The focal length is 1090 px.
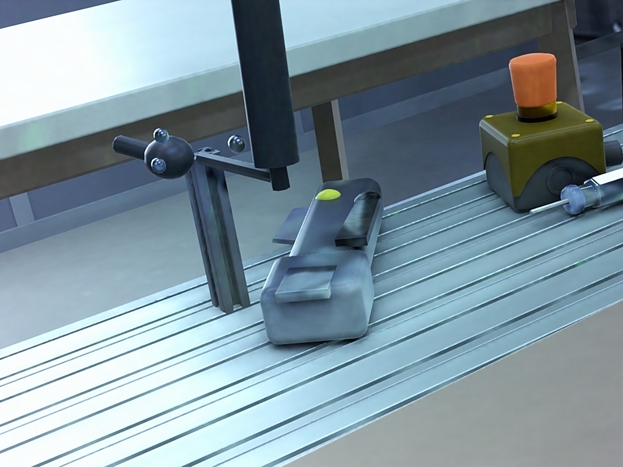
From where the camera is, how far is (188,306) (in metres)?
0.740

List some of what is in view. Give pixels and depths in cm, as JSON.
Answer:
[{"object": "emergency stop button", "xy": [536, 169], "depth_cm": 79.2}, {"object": "dark grey gadget", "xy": [318, 260], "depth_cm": 67.4}, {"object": "screwdriver", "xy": [607, 186], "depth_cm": 77.8}]

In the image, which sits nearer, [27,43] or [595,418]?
[595,418]

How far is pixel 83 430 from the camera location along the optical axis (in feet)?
1.972

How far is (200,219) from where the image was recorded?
2.339ft

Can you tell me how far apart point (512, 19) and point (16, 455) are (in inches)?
22.43

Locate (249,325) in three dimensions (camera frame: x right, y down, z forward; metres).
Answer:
(-0.039, 0.059, 0.697)

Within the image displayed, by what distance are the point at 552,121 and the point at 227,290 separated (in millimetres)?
276

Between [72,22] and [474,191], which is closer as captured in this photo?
[474,191]

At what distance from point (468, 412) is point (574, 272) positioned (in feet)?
1.587

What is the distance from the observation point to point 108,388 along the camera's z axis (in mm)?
643

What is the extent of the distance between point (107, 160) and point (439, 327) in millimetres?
294

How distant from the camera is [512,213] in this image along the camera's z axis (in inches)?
31.79

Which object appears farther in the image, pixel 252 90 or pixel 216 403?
pixel 216 403

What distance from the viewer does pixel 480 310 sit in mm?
663

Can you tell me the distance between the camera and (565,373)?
0.237 metres

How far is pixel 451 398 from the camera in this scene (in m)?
0.235

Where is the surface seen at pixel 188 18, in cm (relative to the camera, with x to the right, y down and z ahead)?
(-11.9, -20.7, 105.5)
